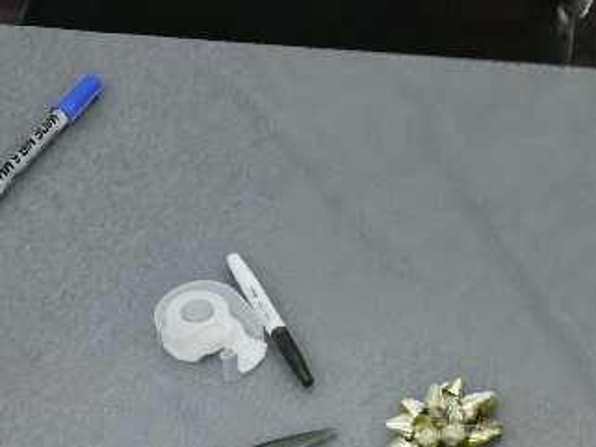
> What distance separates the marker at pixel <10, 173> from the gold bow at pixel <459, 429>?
They're about 1.4 feet apart.
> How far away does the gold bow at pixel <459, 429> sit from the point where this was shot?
Roughly 6.5 feet from the viewpoint.
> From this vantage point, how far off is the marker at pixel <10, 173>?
Estimated at 7.4 feet.
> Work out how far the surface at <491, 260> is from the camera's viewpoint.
Estimated at 7.0 feet.
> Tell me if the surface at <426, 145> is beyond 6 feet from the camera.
yep
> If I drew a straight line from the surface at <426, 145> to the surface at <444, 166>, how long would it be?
~0.1 feet
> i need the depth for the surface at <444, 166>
I'd estimate 7.3 feet.
